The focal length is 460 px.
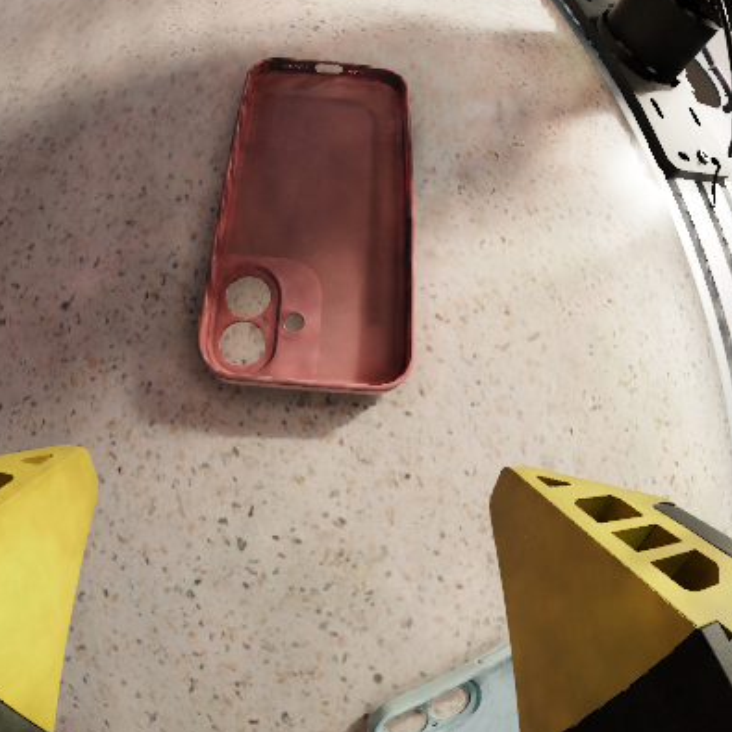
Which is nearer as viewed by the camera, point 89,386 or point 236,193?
point 89,386

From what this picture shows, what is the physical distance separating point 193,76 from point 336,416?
0.563ft

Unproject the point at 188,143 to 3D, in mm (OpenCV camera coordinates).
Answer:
(-75, -95, 171)

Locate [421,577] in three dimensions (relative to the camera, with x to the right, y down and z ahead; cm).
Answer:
(2.1, 7.5, 15.1)

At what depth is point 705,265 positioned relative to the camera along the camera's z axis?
21.1 cm

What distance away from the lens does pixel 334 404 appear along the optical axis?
15.9 cm

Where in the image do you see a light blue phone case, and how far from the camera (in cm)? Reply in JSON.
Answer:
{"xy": [488, 719], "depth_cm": 14.1}

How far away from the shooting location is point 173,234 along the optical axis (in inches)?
6.36

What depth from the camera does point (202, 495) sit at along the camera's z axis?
0.477ft

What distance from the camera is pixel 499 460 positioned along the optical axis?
16.4 cm

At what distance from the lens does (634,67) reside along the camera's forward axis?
8.38 inches

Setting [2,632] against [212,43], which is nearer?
[2,632]

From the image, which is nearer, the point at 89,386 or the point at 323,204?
the point at 89,386

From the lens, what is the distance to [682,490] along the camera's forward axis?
0.575 ft

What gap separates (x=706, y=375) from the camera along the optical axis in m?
0.190

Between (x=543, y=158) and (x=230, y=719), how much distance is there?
27.5cm

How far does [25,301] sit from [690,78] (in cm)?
66.1

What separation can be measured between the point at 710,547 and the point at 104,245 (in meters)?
0.202

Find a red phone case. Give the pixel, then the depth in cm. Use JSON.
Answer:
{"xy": [323, 225], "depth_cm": 16.9}
